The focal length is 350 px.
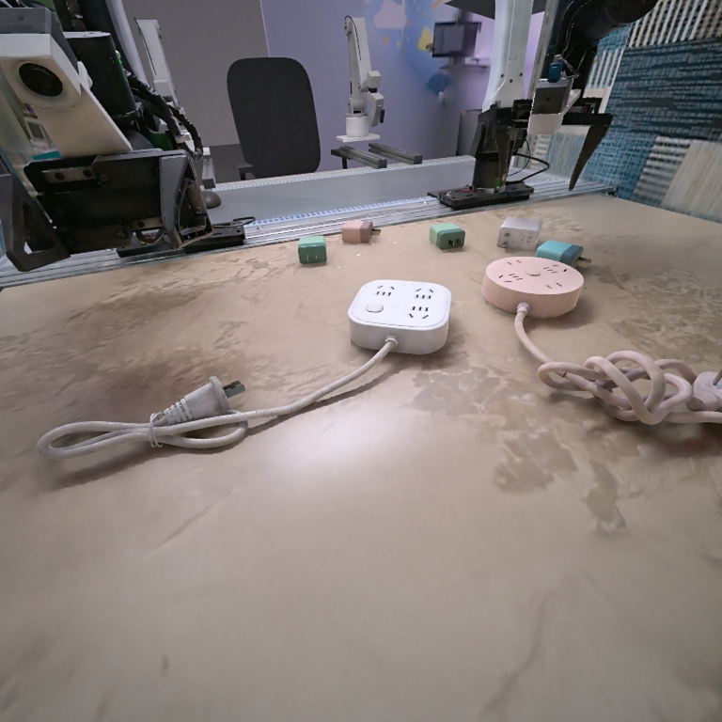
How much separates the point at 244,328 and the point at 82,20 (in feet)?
1.07

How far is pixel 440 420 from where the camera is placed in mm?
262

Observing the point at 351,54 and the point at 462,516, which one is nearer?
the point at 462,516

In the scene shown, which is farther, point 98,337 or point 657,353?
point 98,337

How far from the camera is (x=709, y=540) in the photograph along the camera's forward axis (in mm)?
187

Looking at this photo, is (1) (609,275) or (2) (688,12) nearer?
(1) (609,275)

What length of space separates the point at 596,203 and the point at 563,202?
2.36 inches

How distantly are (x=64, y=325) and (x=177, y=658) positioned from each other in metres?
0.40

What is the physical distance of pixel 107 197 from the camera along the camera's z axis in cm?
28.7

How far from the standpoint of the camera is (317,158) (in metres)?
2.08

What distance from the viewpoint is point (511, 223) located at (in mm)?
523

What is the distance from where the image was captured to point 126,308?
431 millimetres

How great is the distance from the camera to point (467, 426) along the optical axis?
0.26 m

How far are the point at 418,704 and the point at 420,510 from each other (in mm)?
84

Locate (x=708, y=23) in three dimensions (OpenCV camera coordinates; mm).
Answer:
(591, -575, 588)

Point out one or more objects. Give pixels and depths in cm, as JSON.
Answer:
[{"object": "white square power strip", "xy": [402, 310], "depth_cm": 33.3}, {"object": "white plug", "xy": [513, 237], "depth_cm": 51.3}, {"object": "pink round power strip", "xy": [512, 287], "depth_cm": 36.3}, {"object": "white power cord", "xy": [328, 388], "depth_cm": 28.2}, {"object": "bundled pink power cord", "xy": [698, 391], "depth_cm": 24.9}, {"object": "white bundled cord", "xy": [208, 399], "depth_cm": 26.3}]

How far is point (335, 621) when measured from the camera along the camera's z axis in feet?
0.55

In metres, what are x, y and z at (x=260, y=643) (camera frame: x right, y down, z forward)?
(-0.047, 0.131, 0.161)
